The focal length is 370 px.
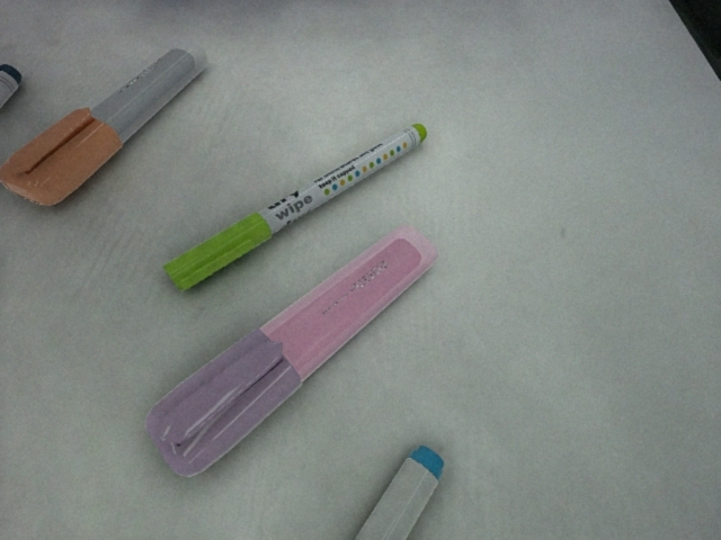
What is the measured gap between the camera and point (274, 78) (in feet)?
0.728

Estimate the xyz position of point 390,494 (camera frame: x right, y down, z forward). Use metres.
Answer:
(0.009, 0.069, 0.114)

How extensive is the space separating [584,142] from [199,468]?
0.817ft

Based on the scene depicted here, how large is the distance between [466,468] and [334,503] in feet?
0.152

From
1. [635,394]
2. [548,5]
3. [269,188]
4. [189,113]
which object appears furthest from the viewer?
[548,5]

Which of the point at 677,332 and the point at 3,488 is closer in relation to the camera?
the point at 3,488

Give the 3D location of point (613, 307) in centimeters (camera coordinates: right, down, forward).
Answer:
(11.2, 1.7, 16.5)

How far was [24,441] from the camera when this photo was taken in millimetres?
119

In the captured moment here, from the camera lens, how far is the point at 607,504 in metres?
0.126

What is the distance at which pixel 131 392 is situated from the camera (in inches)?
5.10

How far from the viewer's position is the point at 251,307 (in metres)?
0.149

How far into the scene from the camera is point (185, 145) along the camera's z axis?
0.189 m

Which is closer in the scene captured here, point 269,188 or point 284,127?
point 269,188

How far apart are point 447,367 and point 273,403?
0.220ft

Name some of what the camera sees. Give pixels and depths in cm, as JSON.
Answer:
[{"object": "white pen", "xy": [402, 498], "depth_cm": 11.1}, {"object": "purple cap", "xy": [181, 437], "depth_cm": 10.6}, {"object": "orange cap", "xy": [69, 137], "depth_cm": 16.1}, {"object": "light green cap", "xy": [228, 243], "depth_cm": 14.8}, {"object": "light green capped pen", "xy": [318, 191], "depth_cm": 16.8}]

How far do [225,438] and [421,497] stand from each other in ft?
0.203

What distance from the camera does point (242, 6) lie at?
258 mm

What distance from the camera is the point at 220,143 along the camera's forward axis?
192 mm
